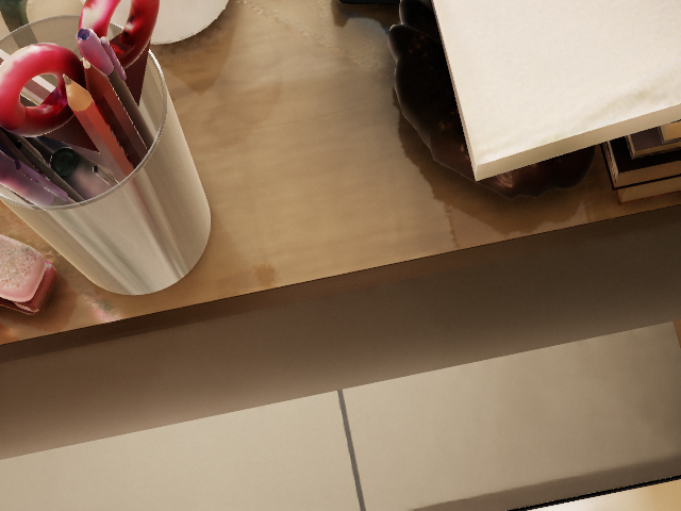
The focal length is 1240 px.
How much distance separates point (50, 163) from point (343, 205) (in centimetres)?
12.6

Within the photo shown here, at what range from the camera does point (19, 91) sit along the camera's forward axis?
0.37m

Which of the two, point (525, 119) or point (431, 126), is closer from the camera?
point (525, 119)

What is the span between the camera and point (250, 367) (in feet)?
2.58

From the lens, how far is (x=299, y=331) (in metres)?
0.73

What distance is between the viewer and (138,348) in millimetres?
702

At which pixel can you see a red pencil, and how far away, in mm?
[103,86], 383 mm

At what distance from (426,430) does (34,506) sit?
40.3 centimetres

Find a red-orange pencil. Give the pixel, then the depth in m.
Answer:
(111, 153), 0.411 m

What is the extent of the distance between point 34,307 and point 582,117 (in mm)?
234

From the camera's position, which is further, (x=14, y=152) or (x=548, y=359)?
(x=548, y=359)

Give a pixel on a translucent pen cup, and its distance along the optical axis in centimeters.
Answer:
(133, 246), 45.7 centimeters

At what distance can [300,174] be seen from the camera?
1.739 ft

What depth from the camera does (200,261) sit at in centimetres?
52.1

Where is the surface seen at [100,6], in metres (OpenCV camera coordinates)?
(-0.073, -0.076, 0.378)

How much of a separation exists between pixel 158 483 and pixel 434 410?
28.9 cm

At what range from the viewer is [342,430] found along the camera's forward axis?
125.1cm

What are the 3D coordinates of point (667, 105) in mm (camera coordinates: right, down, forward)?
(114, -52, 430)

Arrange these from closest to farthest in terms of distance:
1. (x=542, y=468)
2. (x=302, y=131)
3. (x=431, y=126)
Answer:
(x=431, y=126) → (x=302, y=131) → (x=542, y=468)

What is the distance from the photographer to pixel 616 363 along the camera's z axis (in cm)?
125.1
